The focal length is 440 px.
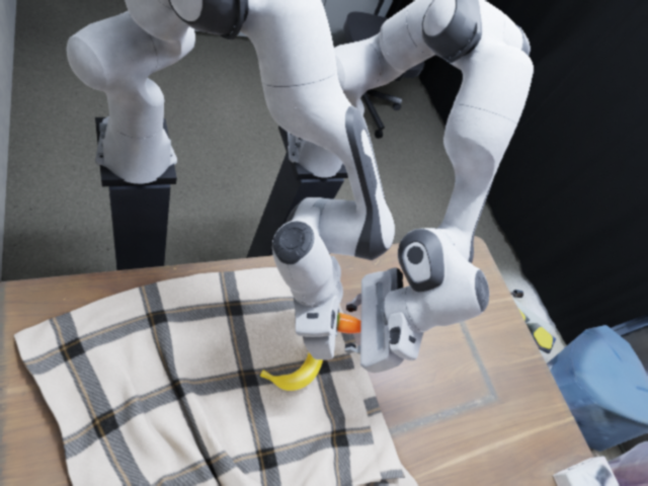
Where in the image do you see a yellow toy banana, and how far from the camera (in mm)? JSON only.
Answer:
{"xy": [288, 380], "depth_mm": 920}

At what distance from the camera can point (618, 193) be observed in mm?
2108

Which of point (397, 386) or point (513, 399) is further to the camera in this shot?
point (513, 399)

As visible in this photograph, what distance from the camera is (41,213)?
187.2 cm

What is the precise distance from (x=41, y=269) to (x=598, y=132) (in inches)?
101.05

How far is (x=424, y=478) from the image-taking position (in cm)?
94.8

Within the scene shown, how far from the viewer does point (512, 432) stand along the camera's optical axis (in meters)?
1.076

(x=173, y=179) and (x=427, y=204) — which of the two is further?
(x=427, y=204)

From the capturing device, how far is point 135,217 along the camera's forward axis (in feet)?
3.880

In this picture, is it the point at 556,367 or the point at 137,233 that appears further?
the point at 556,367

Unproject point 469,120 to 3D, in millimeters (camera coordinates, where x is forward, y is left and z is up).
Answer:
(714, -234, 196)

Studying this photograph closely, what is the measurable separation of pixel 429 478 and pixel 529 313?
136.3 centimetres

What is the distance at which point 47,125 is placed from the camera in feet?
6.904

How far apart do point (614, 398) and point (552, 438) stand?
1019 millimetres

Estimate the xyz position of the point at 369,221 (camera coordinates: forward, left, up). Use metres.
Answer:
(0.705, -0.072, 0.035)

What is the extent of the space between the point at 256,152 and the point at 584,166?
170.6 cm

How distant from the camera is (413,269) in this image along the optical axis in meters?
0.772

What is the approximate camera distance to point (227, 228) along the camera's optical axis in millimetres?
2135
